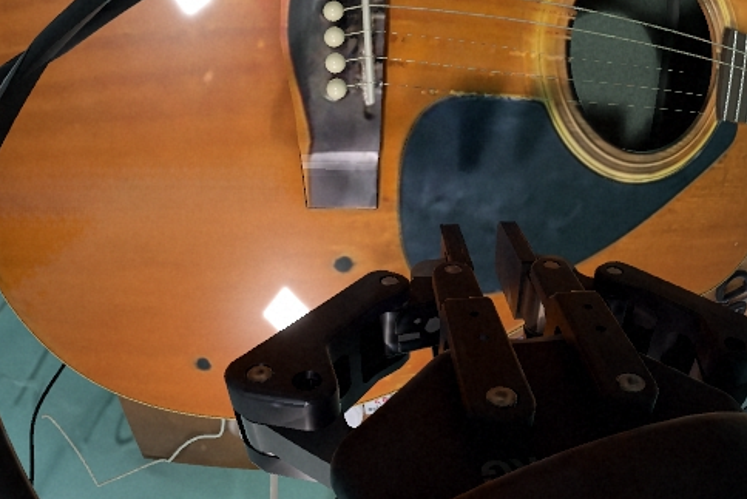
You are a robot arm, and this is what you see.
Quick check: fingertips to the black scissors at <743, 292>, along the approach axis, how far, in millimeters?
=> Approx. 196 mm.
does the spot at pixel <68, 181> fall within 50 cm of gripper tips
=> Yes.
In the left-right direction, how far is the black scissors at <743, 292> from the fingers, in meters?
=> 0.364 m to the right.
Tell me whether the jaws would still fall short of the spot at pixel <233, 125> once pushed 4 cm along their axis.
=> No.
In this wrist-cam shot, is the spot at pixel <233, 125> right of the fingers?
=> No.
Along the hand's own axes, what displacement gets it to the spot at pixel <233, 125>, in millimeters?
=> 99 mm to the left, then 45 mm up, then 23 mm forward.
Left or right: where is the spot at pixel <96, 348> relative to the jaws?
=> Left.
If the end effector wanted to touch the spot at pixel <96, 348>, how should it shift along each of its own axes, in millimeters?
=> 197 mm to the left, then 69 mm down, then 8 mm forward.
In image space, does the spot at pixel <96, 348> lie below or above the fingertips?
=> Below.
